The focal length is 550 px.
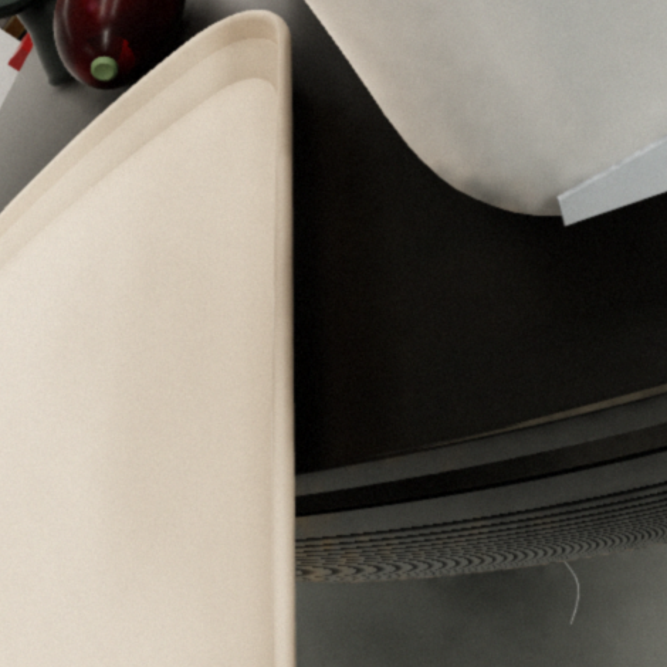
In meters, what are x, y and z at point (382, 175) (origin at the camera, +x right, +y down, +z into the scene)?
(0.011, -0.036, 0.122)

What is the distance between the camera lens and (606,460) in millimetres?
115

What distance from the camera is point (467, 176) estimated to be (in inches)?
2.51

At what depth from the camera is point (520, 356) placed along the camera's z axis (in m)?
0.088

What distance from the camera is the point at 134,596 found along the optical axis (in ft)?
0.376

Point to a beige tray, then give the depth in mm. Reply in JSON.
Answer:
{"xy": [155, 234], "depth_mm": 166}

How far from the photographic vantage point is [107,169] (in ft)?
0.693

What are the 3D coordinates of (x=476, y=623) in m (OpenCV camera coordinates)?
(0.265, 0.519, 0.885)

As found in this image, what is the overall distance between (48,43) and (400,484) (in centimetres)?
38.8

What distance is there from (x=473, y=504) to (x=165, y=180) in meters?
0.142

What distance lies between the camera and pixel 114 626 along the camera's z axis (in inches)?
4.52

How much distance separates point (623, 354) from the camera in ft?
0.256

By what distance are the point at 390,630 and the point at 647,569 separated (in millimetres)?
499

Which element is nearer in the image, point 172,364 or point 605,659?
point 172,364

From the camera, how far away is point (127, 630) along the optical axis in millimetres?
112

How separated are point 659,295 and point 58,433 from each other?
0.166m

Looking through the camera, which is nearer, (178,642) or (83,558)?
(178,642)

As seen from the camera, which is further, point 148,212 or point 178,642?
point 148,212
